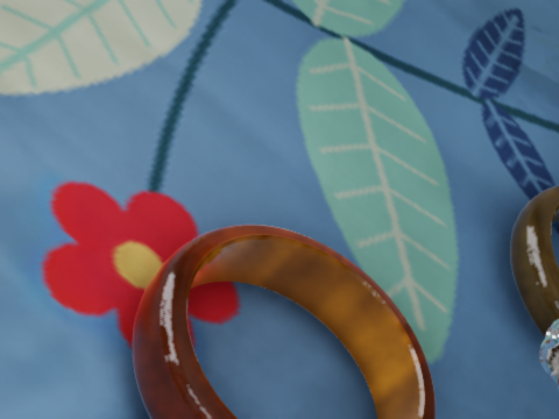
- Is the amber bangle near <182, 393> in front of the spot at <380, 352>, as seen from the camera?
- yes
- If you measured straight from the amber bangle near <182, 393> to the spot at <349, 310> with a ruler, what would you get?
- 7 cm
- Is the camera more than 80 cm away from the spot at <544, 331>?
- no
